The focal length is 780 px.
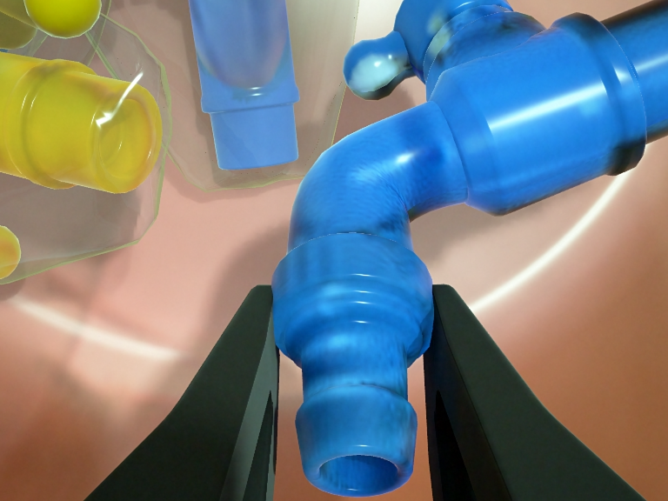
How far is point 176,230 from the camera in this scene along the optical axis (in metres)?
0.186

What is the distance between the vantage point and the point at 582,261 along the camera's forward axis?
0.647ft

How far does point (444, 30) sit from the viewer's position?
0.132 m

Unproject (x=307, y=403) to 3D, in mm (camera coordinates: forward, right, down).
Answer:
(95, -3, 19)

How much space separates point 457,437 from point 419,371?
0.338 feet

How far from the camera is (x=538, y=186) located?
118mm

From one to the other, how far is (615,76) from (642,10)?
16mm

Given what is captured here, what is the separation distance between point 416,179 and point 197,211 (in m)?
0.081

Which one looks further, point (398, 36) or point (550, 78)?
point (398, 36)

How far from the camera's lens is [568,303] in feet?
0.637

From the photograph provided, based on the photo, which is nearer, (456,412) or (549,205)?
(456,412)

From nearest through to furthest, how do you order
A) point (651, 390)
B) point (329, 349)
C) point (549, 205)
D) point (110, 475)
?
point (110, 475) → point (329, 349) → point (651, 390) → point (549, 205)

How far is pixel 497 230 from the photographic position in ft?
0.645

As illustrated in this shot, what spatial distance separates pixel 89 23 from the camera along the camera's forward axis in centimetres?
12.4

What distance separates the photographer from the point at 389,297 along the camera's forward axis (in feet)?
0.331

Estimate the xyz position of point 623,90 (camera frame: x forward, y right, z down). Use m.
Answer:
(0.113, 0.042, -0.023)

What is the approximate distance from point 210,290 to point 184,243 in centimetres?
1.3
